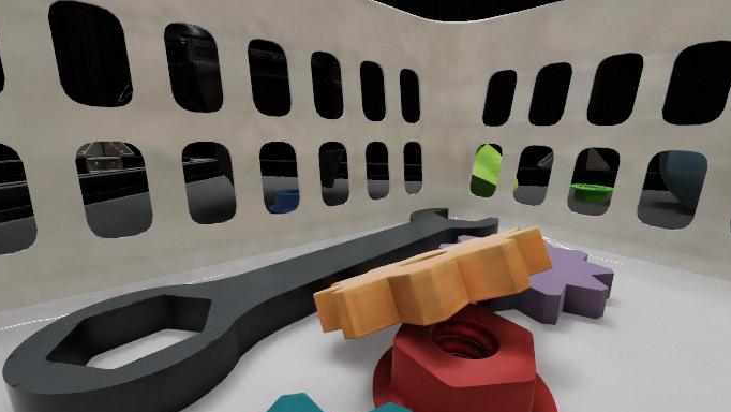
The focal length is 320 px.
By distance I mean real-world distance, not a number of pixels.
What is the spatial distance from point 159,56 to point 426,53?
0.125m

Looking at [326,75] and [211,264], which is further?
[326,75]

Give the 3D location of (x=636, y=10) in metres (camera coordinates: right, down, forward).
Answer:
(0.105, -0.076, 0.122)

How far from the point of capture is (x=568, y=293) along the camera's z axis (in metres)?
0.086

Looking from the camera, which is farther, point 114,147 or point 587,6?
point 114,147

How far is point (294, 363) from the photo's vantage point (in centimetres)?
7.0

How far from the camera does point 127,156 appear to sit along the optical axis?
44.7cm

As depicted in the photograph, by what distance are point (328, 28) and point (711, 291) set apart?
16.9 centimetres

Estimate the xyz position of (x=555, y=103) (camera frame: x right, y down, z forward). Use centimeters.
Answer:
(22.1, -11.8, 36.7)

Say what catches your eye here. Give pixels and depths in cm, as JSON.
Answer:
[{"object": "orange gear", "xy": [424, 288], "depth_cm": 5.1}, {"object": "toy spanner", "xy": [113, 402], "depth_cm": 5.1}, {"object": "green nut", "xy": [593, 195], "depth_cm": 27.2}]

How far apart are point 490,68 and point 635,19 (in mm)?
61

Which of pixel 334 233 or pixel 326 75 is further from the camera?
pixel 326 75

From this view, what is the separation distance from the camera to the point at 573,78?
0.138 meters

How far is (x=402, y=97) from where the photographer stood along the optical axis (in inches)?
15.43

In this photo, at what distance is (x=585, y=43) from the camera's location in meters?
0.135

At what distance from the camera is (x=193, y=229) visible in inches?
4.34

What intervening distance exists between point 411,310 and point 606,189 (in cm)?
29.3

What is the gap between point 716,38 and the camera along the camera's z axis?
4.12 inches
